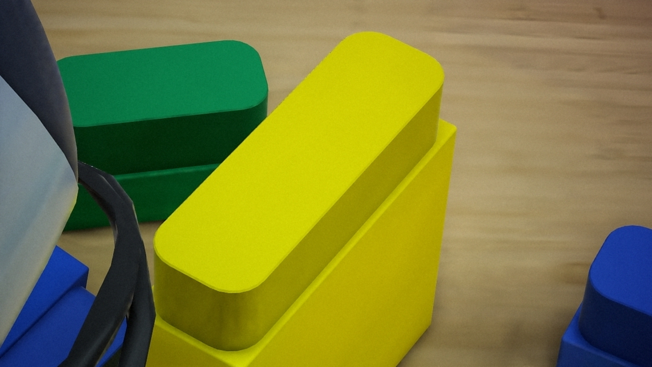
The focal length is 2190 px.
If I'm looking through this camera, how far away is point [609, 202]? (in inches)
24.9 inches
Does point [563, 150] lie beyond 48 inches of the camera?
Nope
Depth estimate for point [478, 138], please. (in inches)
25.5 inches
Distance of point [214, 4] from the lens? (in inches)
26.8 inches
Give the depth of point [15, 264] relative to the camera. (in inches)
9.5 inches
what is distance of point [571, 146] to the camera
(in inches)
25.5 inches
